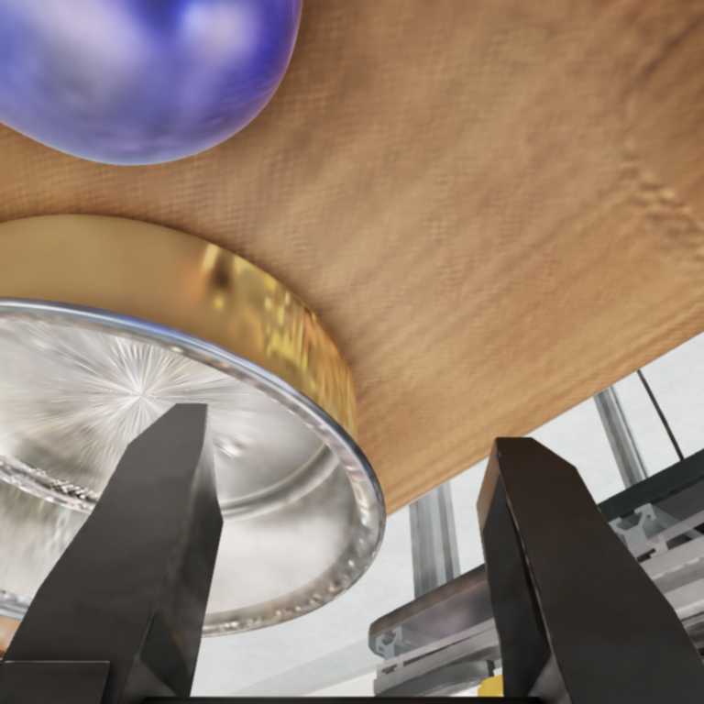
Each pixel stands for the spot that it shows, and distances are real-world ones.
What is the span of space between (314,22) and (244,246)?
37 mm

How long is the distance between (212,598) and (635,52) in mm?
132

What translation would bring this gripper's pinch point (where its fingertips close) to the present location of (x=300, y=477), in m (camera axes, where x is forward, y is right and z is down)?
(0.039, -0.012, 0.009)

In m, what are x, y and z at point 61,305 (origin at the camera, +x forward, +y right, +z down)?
(0.075, -0.034, -0.005)

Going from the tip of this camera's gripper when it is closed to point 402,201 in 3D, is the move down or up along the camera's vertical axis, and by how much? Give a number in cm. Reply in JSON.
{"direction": "up", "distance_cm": 4.5}

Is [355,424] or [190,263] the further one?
[355,424]

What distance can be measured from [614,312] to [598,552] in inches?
1.87

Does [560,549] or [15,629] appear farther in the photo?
[15,629]

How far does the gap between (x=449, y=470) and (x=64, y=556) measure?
90 mm

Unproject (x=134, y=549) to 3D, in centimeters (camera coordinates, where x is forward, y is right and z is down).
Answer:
(8.4, -2.9, 2.6)

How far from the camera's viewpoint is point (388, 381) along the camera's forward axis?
128 millimetres

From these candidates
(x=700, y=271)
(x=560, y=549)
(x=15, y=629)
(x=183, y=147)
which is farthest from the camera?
(x=15, y=629)

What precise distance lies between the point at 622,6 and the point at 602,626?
0.077 meters

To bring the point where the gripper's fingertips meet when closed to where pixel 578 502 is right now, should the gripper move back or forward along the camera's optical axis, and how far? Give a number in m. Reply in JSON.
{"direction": "back", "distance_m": 0.017}

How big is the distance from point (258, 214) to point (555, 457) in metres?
0.061

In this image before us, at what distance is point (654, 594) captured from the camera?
3.13 inches

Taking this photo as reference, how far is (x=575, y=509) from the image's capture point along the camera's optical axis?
91mm

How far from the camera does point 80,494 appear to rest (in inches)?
6.04

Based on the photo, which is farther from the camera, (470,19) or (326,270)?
(326,270)

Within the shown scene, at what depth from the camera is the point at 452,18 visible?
8.1 centimetres

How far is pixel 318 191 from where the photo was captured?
98 millimetres

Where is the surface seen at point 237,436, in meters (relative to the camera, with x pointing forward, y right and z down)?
(0.138, -0.025, 0.019)

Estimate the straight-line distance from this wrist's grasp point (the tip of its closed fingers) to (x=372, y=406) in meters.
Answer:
0.026

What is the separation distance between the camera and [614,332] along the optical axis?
118 millimetres

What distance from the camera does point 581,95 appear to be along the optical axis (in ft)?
0.286

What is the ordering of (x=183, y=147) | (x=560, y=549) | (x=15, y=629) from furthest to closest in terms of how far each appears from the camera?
(x=15, y=629), (x=560, y=549), (x=183, y=147)

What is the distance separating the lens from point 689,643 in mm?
74
